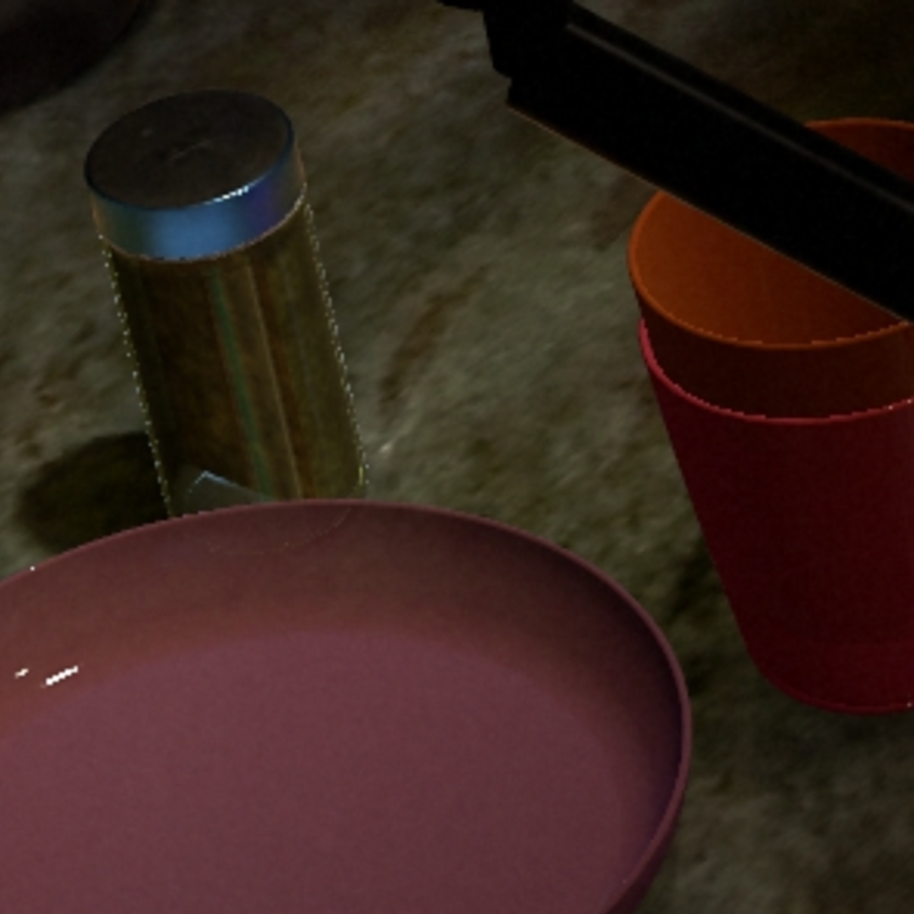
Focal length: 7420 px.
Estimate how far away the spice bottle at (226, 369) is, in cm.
155.6
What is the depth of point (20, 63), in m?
1.732
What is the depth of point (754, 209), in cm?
93.1
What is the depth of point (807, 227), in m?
0.928
